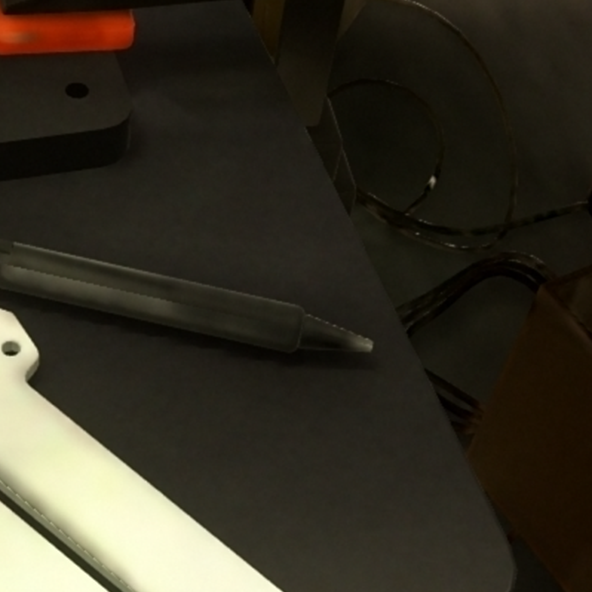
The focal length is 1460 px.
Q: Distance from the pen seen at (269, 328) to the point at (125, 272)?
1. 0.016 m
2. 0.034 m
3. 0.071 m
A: 2. 0.034 m
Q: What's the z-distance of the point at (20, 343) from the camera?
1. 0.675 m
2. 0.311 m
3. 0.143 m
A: 2. 0.311 m
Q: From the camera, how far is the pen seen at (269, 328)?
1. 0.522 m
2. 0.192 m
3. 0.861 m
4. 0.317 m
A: 4. 0.317 m
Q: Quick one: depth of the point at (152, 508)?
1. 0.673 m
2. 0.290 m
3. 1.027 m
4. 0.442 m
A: 2. 0.290 m
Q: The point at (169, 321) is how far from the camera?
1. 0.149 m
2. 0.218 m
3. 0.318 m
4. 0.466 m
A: 3. 0.318 m
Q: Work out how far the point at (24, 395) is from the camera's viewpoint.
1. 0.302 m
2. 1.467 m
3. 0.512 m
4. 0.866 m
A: 1. 0.302 m
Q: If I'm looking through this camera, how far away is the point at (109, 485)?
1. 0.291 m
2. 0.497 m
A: 1. 0.291 m
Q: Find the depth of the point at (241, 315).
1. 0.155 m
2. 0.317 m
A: 2. 0.317 m
